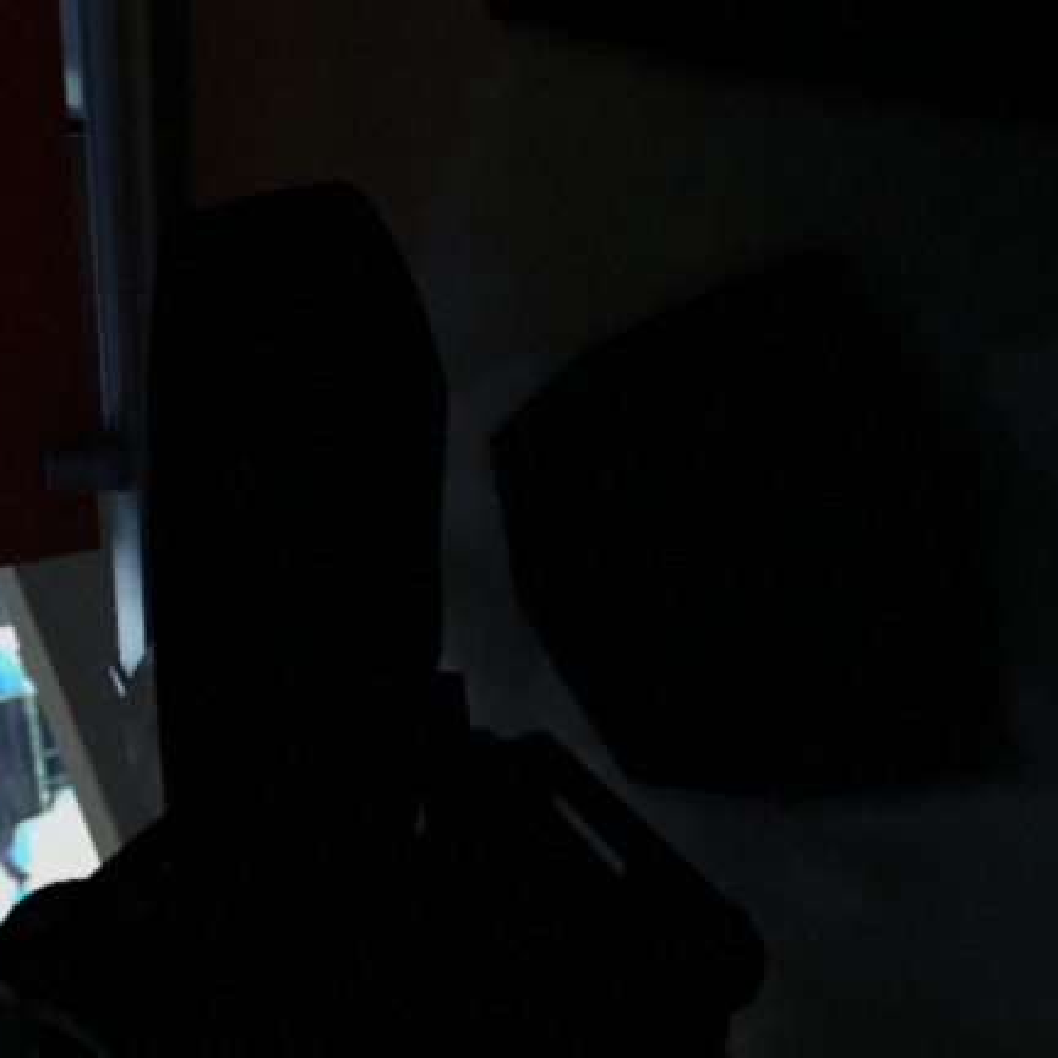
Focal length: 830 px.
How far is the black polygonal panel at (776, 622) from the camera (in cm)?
28.0
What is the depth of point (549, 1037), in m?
0.084
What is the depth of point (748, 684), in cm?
28.8
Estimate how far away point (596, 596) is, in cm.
34.5
